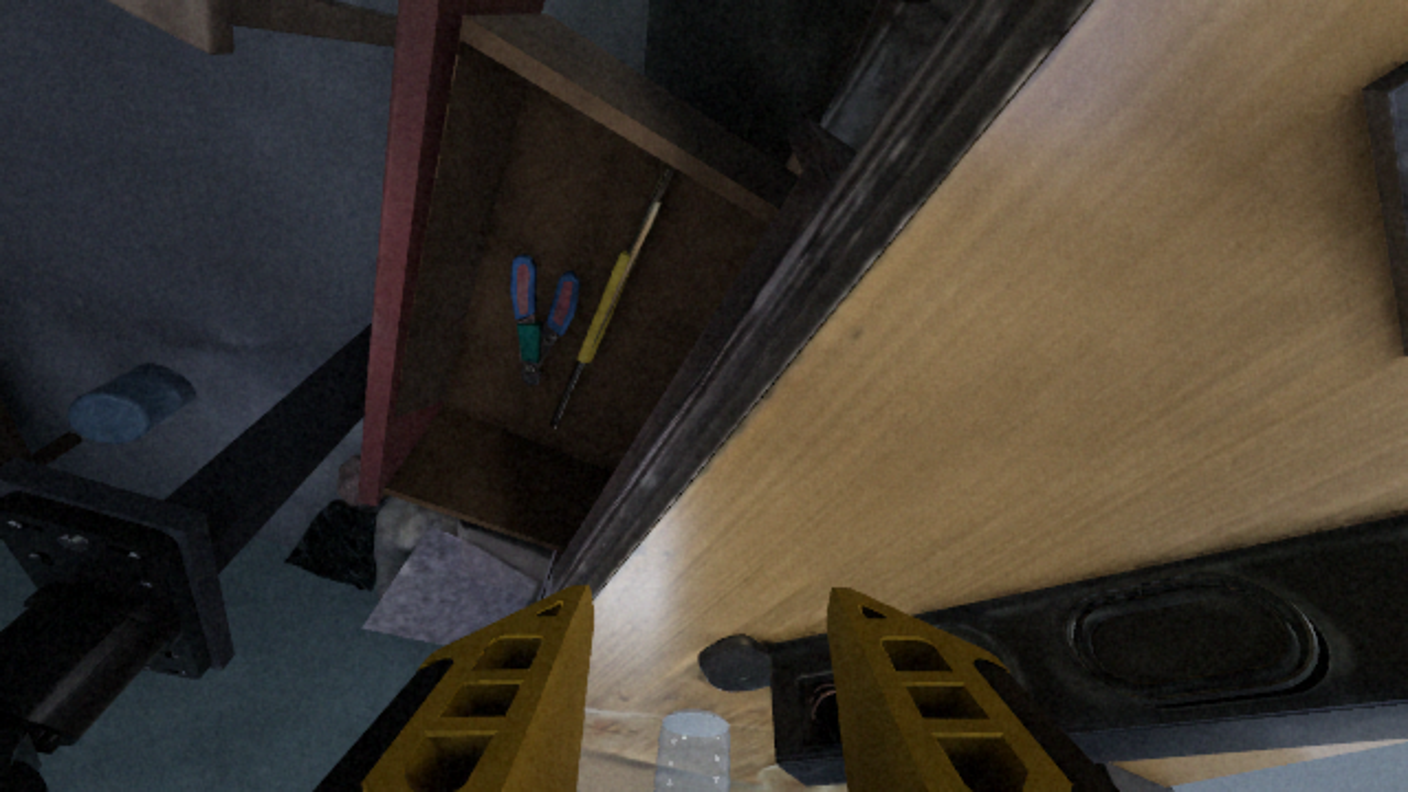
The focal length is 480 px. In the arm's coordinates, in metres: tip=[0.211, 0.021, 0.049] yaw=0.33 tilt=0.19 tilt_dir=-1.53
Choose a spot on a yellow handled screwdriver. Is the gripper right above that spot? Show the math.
Yellow handled screwdriver: pixel (586, 357)
Going straight down, the gripper lands at: (720, 369)
Offset right in the picture ≈ -0.137 m
Offset up in the picture ≈ -0.150 m (as if seen from straight overhead; perspective puts the point's pixel above the landing spot)
Picture right, in the arm's axes = (cos(yaw), sin(yaw)) = (cos(0.33), sin(0.33)) = (0.946, 0.324)
Picture up, in the arm's axes = (-sin(yaw), cos(yaw)) = (-0.324, 0.946)
Move = offset right × picture right + offset up × picture up = -0.137 × (0.946, 0.324) + (-0.150) × (-0.324, 0.946) = (-0.081, -0.186) m
New position = tip + move = (0.211, 0.021) + (-0.081, -0.186) = (0.130, -0.165) m
Length of the move = √((-0.081)² + (-0.186)²) = 0.203 m
Lined up (within 0.02 m)? 0.203 ≥ 0.02, so no
